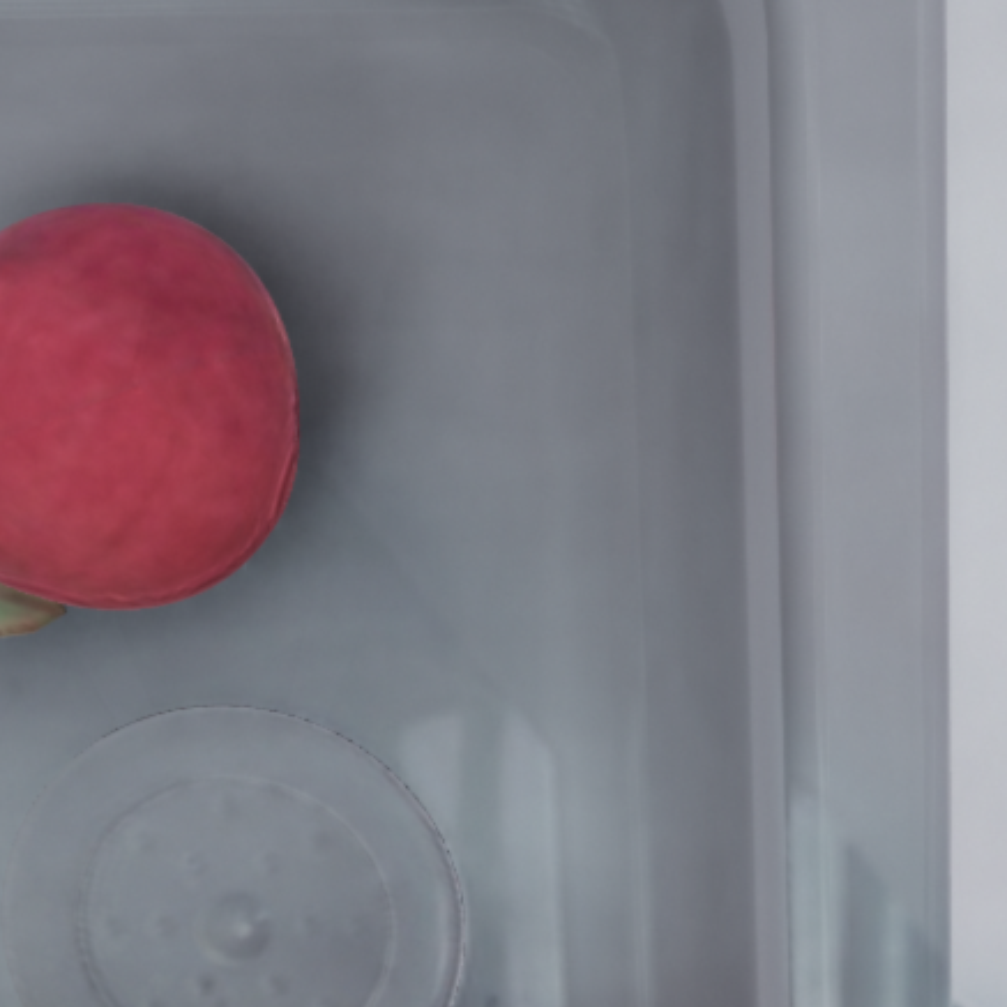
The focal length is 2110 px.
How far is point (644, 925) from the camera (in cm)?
28.7
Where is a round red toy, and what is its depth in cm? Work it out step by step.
Position in the image: (19, 418)
Edges: (52, 210), (137, 610)
Apparent span = sqrt((137 - 52)^2 + (610 - 210)^2) = 409 px
Physical span ≈ 4.6 cm
Depth = focal length * physical span / apparent span = 2110 * 4.6 / 409 = 23.7 cm
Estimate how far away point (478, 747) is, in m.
0.281
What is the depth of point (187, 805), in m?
0.281
